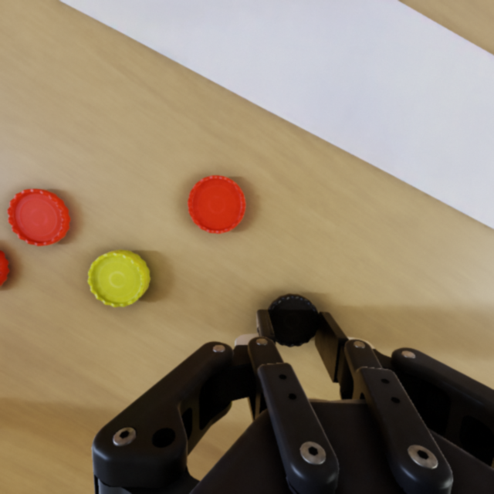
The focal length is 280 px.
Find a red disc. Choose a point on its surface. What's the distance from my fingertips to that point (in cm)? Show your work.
Where the fingertips would meet: pixel (290, 324), depth ≈ 16.7 cm
Red disc: pixel (208, 210), depth ≈ 15.5 cm
Forward = object depth − fingertip depth = 15.5 − 16.7 = -1.2 cm
Right of the fingertips ≈ -4.8 cm
Down from the fingertips ≈ -6.7 cm
Distance = √(forward² + right² + down²) = √((-1.2)² + (-4.8)² + (-6.7)²) = 8.3 cm
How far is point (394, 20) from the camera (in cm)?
14.0
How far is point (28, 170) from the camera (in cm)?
15.6
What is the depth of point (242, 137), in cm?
15.2
